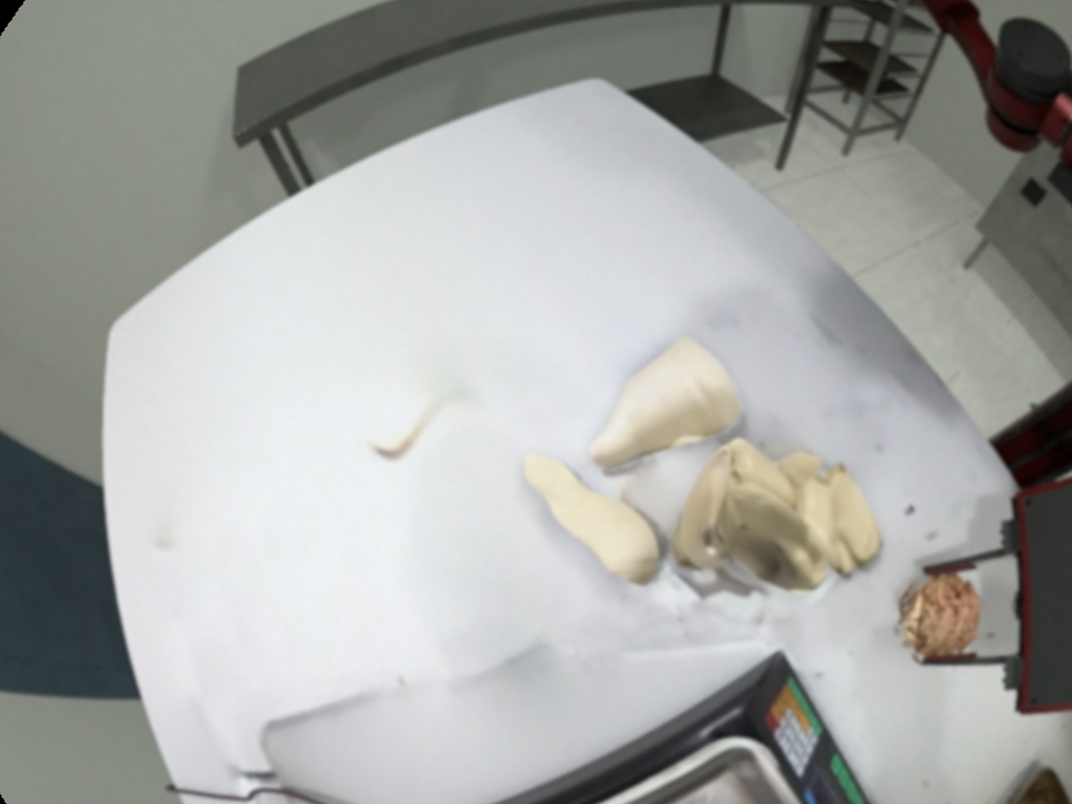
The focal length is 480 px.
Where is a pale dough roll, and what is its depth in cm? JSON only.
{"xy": [569, 505], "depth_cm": 37.1}
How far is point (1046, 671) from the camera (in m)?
0.178
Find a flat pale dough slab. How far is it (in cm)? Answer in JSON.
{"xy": [673, 392], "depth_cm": 41.7}
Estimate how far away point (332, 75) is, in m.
0.799
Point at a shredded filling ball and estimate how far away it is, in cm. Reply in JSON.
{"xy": [933, 623], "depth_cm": 27.1}
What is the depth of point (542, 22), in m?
0.908
